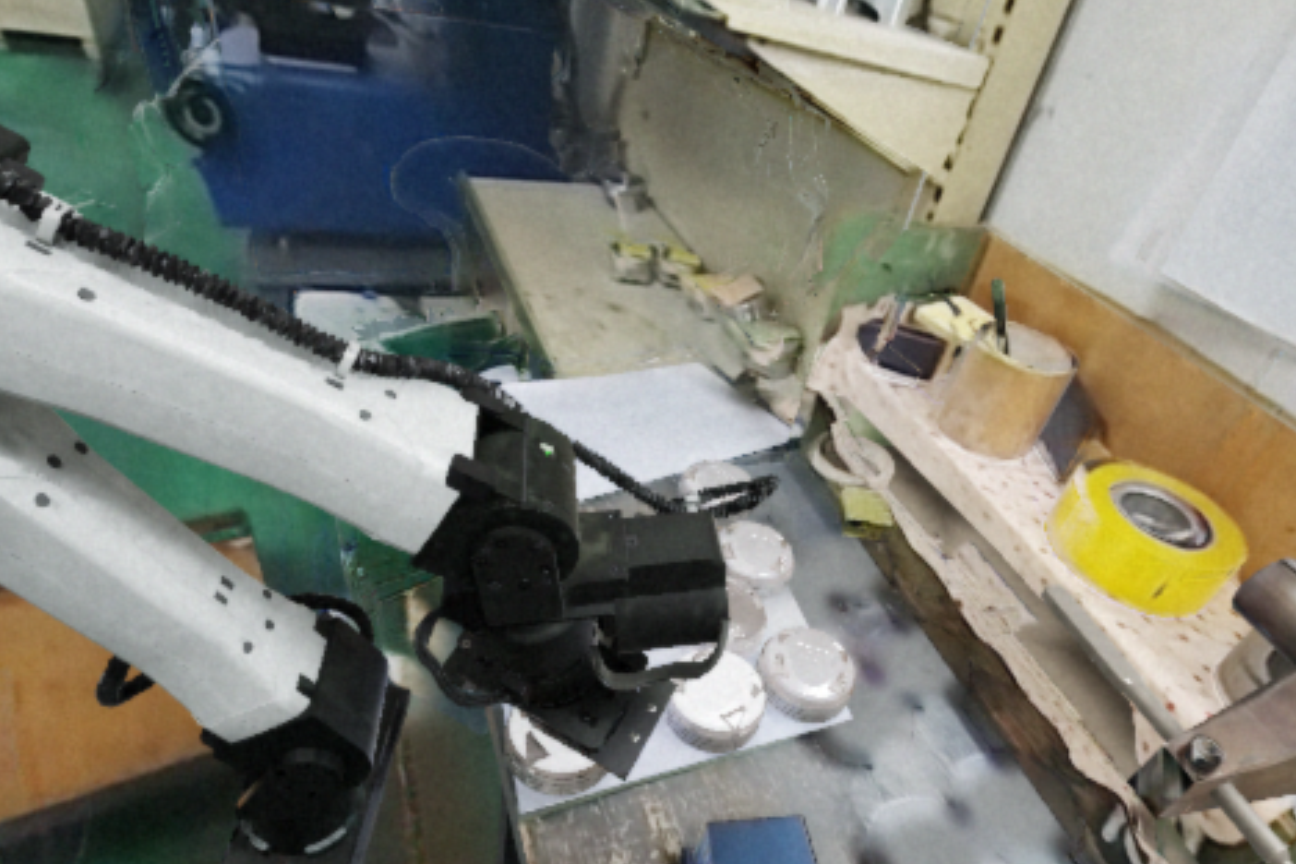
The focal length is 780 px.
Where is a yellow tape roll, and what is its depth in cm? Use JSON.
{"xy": [1128, 555], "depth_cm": 56.8}
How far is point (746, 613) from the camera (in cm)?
67.3
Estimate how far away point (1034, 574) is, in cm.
62.3
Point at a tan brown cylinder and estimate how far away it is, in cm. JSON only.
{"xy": [1014, 391], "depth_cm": 66.8}
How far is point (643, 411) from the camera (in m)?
0.978
